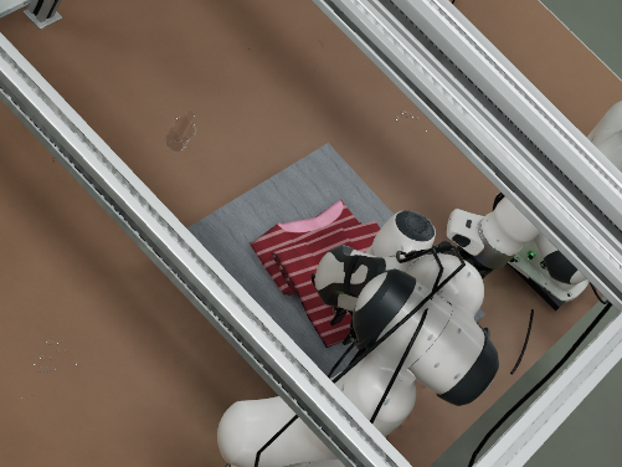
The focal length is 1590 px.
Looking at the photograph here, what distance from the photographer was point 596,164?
1636 millimetres

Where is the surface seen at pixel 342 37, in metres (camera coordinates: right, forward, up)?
(0.068, 3.484, 0.428)

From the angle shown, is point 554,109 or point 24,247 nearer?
point 554,109

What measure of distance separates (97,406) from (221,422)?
0.406 meters

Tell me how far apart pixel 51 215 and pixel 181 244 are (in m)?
1.558

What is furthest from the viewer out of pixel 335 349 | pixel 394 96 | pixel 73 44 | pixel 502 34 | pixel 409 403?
pixel 502 34

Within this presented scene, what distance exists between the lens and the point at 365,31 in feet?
5.306

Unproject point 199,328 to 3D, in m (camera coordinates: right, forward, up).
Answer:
(-0.201, 2.879, -0.171)

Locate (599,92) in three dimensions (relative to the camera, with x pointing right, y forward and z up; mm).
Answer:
(684, 3770, 335)

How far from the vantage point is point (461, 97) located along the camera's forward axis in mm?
1614

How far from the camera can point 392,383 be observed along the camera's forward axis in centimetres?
212.3

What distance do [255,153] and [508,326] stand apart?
2.027ft

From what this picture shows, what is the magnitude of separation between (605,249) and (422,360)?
1.981 ft

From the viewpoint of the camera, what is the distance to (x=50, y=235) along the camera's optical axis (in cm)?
285.2

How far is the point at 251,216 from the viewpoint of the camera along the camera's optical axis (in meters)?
2.981

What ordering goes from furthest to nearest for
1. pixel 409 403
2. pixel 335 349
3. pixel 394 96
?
pixel 394 96, pixel 335 349, pixel 409 403

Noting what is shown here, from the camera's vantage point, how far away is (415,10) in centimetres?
164.9

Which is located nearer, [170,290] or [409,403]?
[409,403]

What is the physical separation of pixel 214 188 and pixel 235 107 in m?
0.224

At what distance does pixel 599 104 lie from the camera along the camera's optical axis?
3.744m

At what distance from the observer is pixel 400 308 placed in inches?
83.93

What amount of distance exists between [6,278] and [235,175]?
55.6cm

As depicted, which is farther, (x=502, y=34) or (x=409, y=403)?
(x=502, y=34)
